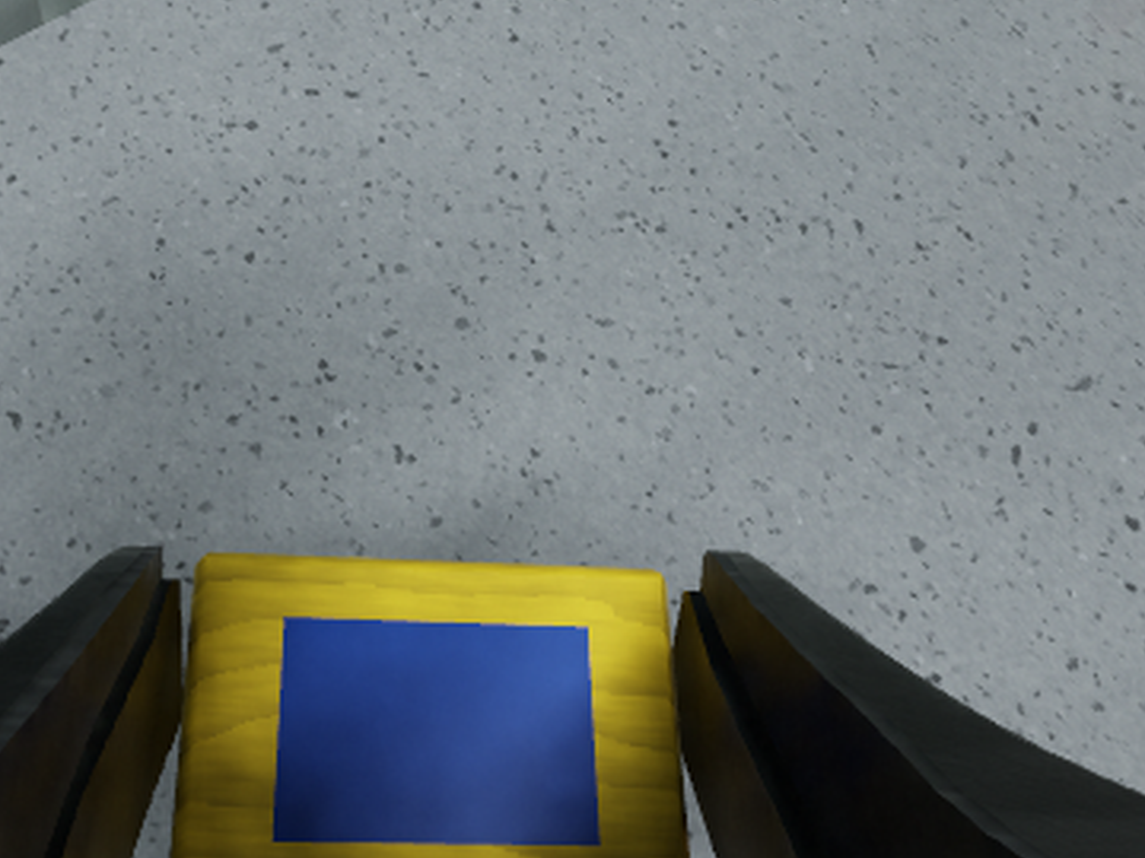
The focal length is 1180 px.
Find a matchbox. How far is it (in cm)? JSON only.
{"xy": [383, 792], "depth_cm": 10.8}
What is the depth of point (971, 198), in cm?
23.9
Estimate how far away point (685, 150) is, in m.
0.239
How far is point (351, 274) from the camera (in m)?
0.221
